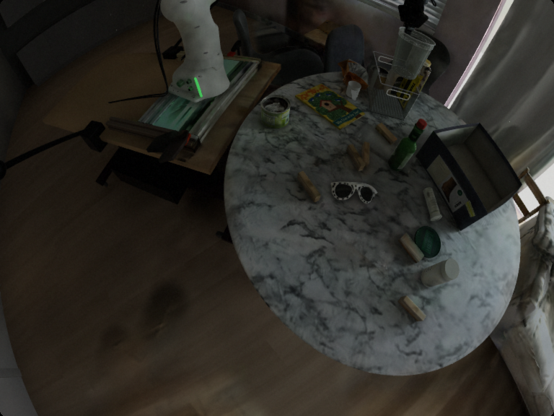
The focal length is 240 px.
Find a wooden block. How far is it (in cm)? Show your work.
Pixel: (314, 193)
Endpoints: (298, 172), (318, 200)
Size in the image = √((318 − 298)² + (200 − 172)²) = 34 px
True size ≈ 8.1 cm
Distance = focal length × true size / size in the image = 240 × 8.1 / 34 = 57.2 cm
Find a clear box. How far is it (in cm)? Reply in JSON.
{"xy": [387, 106], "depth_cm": 67.2}
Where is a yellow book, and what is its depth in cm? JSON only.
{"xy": [347, 110], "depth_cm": 69.5}
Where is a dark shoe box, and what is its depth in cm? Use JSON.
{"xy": [469, 169], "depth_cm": 62.9}
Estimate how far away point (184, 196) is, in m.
1.392
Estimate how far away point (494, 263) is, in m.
0.485
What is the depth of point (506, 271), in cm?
47.3
